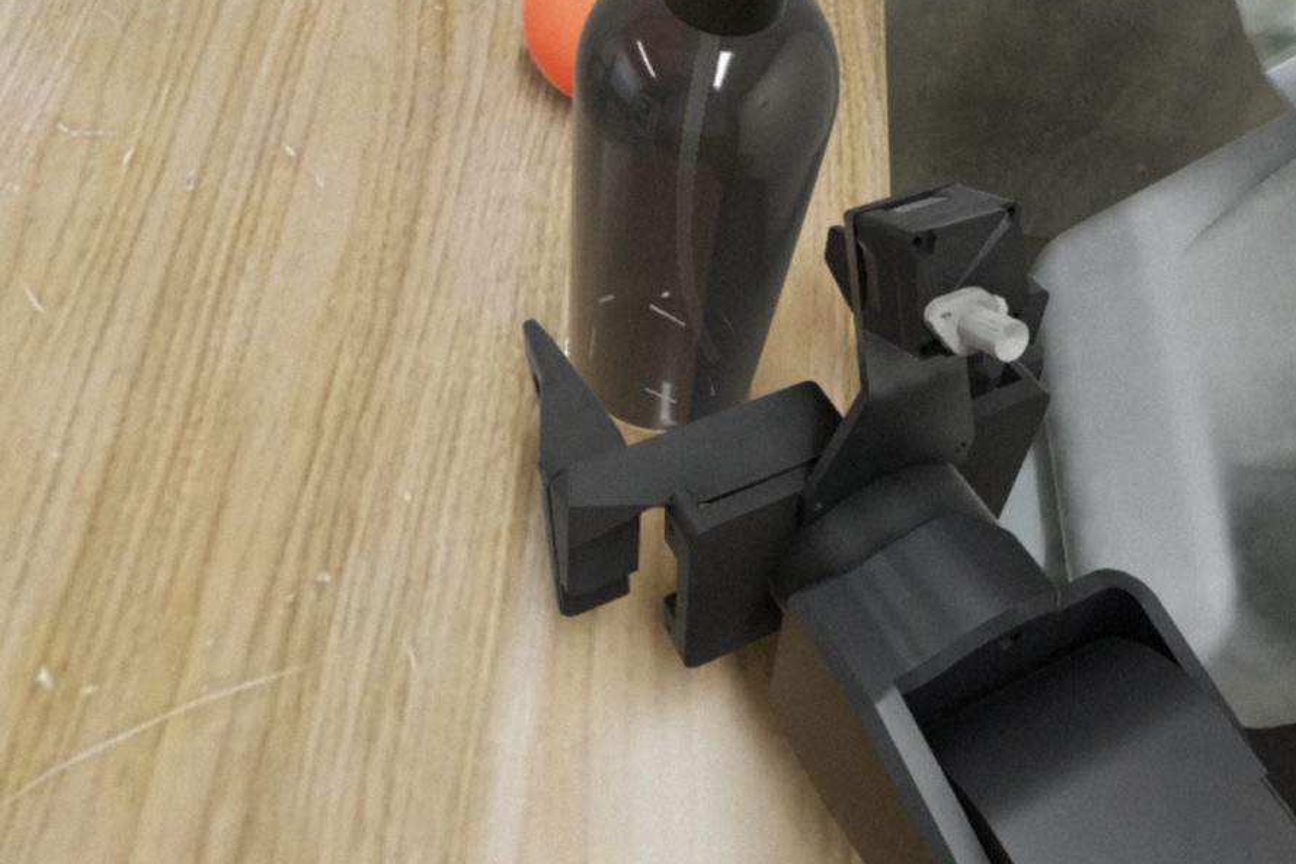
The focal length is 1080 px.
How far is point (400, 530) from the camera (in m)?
0.33
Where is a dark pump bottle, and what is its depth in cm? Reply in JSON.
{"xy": [675, 165], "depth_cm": 24.4}
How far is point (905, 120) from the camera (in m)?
1.44
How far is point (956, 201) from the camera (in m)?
0.20
